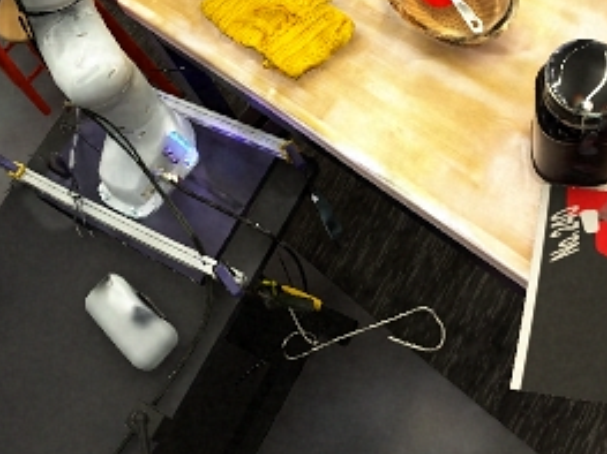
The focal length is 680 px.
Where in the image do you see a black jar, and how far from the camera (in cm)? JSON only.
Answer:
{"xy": [585, 97], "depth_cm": 71.0}

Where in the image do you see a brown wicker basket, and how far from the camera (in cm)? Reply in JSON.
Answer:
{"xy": [490, 1], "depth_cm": 96.8}

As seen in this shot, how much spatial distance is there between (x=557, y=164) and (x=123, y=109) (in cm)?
68.0

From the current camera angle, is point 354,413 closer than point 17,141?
Yes

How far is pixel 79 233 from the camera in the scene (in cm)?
126.9

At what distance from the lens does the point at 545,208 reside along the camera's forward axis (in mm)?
857

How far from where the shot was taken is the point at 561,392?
763mm

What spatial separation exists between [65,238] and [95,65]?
49.2cm

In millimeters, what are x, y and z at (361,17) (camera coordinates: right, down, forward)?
(94, -341, 1064)

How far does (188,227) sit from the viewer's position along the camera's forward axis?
3.768 ft

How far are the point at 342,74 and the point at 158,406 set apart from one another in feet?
2.052

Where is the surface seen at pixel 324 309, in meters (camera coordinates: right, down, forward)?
(0.056, 0.225, 1.828)

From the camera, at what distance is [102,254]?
1.248 metres

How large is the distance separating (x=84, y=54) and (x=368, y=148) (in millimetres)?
429

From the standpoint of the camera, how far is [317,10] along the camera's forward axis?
1058 mm

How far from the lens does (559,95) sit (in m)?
0.723

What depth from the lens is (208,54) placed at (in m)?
1.118
